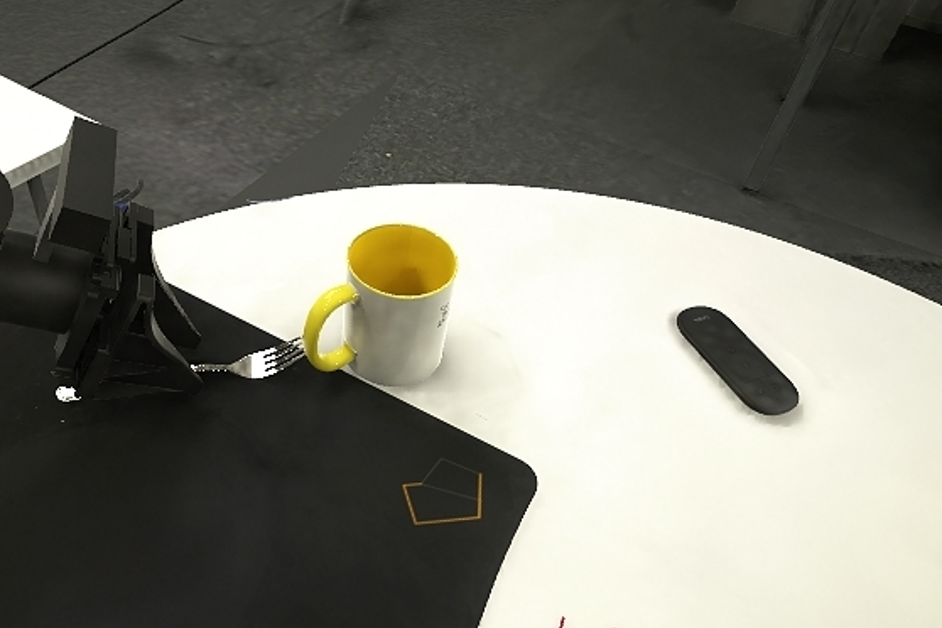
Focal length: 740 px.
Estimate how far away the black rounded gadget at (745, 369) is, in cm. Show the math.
Real span ~ 11.9 cm
Edges: (684, 309), (787, 411)
Span in the image = sqrt((787 - 684)**2 + (411 - 309)**2) = 145 px
Distance = focal length * real span / span in the image = 740 * 11.9 / 145 = 60.7 cm
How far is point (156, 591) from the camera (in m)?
0.439
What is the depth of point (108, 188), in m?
0.412
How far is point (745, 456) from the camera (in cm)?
55.3
